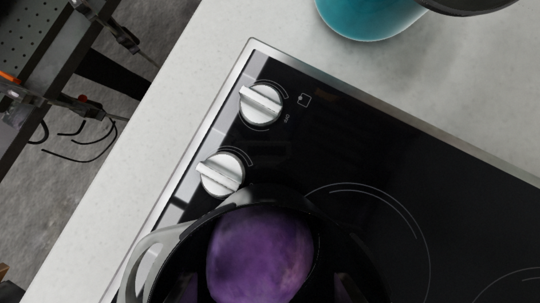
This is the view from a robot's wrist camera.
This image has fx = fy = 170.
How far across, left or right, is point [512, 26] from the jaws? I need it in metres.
0.259 m to the right
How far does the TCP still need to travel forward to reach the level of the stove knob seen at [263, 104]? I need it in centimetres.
4.7 cm
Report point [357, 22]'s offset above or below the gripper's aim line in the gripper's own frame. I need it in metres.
0.179 m up
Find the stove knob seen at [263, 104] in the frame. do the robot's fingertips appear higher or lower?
lower
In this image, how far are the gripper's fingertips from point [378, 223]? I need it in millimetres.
122 mm
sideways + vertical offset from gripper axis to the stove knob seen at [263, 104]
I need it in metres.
0.001 m to the left, 0.108 m up
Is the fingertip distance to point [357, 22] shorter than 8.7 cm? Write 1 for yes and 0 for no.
0
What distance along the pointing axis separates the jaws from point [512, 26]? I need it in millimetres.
72 mm
